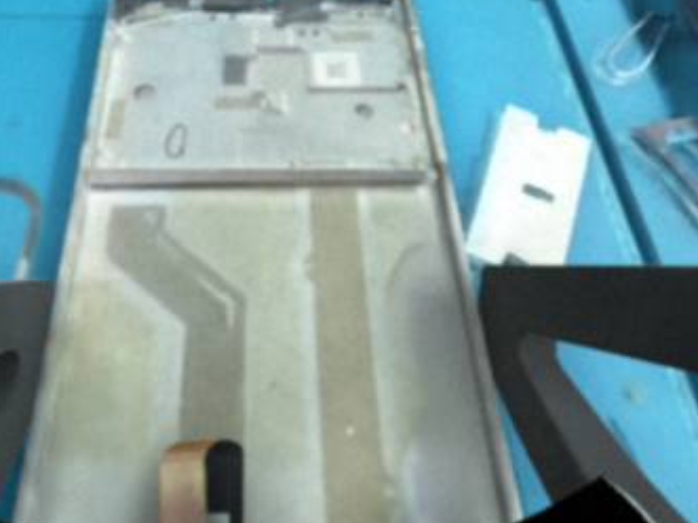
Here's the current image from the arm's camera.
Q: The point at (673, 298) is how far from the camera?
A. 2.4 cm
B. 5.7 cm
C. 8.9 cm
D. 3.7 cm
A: B
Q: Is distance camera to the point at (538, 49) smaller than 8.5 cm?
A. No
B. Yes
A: A
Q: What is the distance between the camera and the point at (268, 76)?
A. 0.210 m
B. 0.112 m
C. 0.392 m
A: B
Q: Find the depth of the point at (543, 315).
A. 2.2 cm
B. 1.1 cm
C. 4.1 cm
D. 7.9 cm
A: D
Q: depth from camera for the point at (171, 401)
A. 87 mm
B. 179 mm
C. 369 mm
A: A
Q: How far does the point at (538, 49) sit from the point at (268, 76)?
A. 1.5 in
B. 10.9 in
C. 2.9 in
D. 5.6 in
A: C
